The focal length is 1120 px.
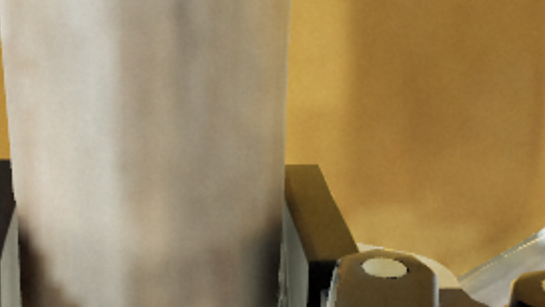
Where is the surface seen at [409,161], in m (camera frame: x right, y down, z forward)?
(0.028, 0.002, 0.233)

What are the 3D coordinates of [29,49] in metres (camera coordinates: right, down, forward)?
(-0.030, -0.013, 0.134)

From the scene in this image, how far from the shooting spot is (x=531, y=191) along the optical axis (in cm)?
23.0

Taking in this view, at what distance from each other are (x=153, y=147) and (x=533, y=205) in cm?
11.7

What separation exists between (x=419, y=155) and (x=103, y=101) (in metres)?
0.112

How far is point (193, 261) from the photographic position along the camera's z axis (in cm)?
14.2

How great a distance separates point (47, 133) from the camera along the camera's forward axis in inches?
5.38

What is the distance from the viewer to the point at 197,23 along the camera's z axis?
131 mm

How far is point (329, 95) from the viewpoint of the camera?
233 millimetres

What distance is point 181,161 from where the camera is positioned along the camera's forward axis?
136mm

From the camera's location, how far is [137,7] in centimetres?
12.8

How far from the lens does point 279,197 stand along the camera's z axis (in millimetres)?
153

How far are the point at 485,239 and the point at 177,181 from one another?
114 mm

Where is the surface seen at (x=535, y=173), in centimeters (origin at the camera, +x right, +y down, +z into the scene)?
(5.2, 0.4, 22.8)

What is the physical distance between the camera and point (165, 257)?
0.461 ft
